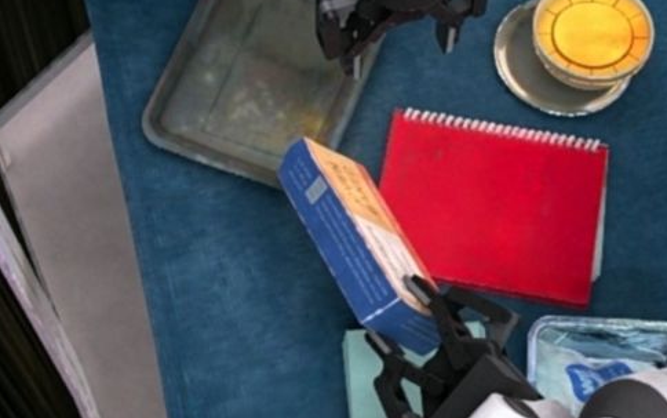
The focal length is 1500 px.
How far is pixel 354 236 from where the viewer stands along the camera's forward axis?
4.014 ft

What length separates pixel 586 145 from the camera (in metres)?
1.448

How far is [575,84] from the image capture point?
1454 mm

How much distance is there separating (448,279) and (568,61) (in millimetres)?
257

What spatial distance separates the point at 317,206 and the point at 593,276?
296mm

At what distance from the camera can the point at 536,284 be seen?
1.379 metres

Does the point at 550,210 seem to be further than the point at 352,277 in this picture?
Yes

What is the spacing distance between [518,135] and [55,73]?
0.992 m

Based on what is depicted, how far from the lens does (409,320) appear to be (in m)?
1.205

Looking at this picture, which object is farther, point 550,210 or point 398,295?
point 550,210

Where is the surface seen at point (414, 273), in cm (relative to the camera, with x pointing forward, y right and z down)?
(124.7, 6.7, 5.4)

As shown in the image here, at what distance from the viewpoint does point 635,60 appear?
1.453m

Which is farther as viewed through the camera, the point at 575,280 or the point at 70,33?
the point at 70,33

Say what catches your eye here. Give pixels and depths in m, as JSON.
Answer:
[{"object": "red spiral notebook", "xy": [476, 184], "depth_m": 1.429}, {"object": "bowl", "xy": [538, 44], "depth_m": 1.448}]

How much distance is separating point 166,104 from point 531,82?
0.363m

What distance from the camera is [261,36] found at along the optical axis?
1514 mm

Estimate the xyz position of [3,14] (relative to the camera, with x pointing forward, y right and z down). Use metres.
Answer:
(2.038, -0.447, -0.263)

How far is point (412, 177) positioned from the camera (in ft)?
4.696
